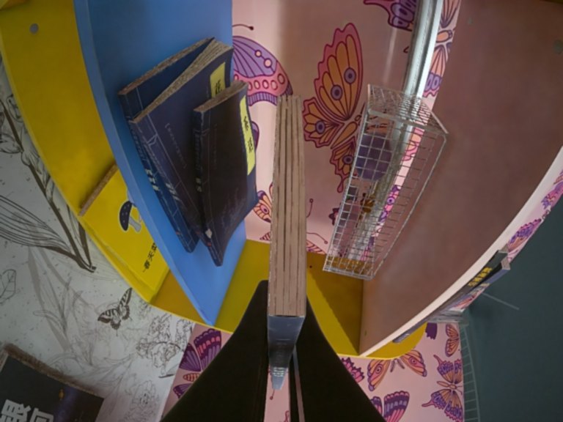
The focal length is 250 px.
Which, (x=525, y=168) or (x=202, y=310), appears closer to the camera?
(x=525, y=168)

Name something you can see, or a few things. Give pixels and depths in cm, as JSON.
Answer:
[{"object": "dark blue book", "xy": [163, 125], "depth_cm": 14.7}]

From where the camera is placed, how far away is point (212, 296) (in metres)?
0.363

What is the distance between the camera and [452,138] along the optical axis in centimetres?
20.1

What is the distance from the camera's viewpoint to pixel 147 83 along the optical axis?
127 millimetres

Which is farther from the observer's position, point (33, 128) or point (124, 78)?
point (33, 128)

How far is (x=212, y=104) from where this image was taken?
0.183m

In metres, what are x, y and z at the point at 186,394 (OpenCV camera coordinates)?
(-0.021, 0.041, 0.043)

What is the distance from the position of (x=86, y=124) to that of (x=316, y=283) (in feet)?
1.458

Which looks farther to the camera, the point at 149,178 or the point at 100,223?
the point at 100,223

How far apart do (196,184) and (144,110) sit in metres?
0.090

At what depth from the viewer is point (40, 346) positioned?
16.3cm

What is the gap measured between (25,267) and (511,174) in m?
0.424

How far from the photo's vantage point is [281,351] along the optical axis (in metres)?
0.068

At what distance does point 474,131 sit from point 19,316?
0.473 metres

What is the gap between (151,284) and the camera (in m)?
0.359

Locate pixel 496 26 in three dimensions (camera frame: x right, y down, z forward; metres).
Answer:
(0.172, -0.148, 0.107)

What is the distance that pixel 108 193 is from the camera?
0.240 m
